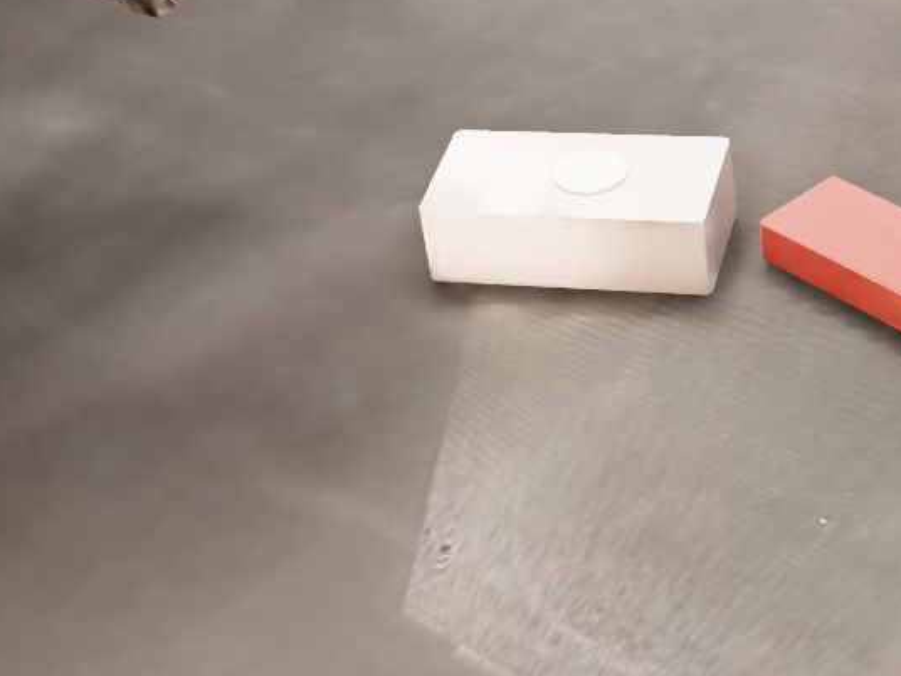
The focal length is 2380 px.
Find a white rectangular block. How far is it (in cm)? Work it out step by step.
Pixel: (626, 187)
Edge pixels: (418, 207), (736, 216)
Apparent span = sqrt((736 - 418)^2 + (216 - 207)^2) = 318 px
True span ≈ 7.5 cm
Depth = focal length * true span / apparent span = 2380 * 7.5 / 318 = 56.1 cm
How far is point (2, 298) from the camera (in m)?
0.601
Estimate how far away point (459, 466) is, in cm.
51.3
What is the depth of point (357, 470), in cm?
51.9
